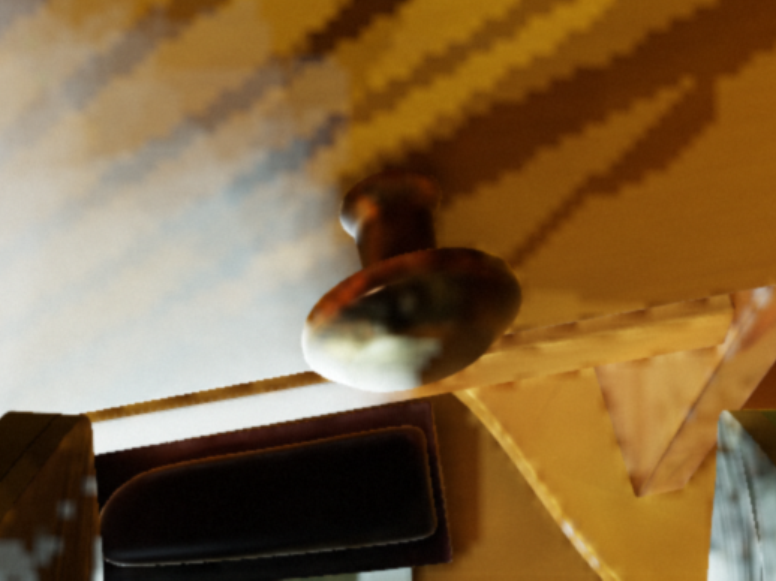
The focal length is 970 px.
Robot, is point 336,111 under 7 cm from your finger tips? yes
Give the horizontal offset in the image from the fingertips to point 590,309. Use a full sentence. The arm's lateral step to align the jaws with point 590,309 is 2.7 cm right.
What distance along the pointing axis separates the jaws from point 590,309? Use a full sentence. Measured along the approach axis, the fingertips are short of point 590,309 by 5.1 cm.
